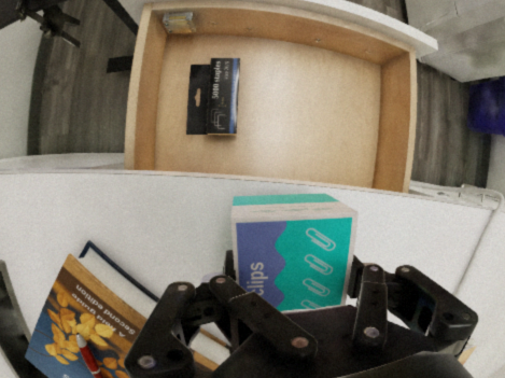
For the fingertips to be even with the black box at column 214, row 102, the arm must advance 17.5cm.
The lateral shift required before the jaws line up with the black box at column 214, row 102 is 6.4cm left.
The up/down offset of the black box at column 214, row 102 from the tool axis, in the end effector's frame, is 13.7cm up.
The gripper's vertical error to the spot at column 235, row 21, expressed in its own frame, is 25.4cm up.
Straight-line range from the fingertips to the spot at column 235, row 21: 30.2cm.
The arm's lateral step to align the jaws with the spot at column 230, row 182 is 3.9cm left.
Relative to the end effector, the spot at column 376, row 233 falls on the right.
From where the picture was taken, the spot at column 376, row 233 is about 22.3cm away.
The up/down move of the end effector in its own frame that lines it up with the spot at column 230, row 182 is 4.5cm up.
